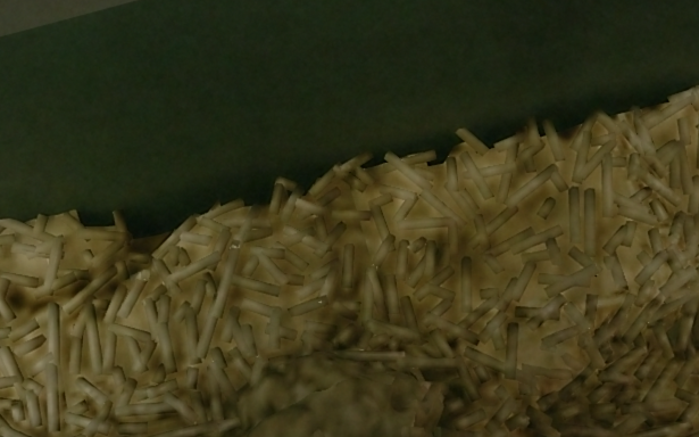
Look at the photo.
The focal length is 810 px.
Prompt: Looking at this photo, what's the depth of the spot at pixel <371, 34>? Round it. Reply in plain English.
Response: Looks like 4 inches.

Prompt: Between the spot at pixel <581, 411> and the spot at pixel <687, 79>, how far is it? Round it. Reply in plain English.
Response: Just about 2 inches.

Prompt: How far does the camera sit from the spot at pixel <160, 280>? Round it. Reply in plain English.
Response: Depth: 4 inches.

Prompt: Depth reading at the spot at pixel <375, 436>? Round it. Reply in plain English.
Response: It's 4 inches away.

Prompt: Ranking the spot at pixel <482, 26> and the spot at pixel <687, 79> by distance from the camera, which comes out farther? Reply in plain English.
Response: It would be the spot at pixel <687, 79>.

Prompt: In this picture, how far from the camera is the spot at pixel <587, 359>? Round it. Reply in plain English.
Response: Approximately 4 inches.

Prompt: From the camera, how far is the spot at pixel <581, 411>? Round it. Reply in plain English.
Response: Estimated at 4 inches.

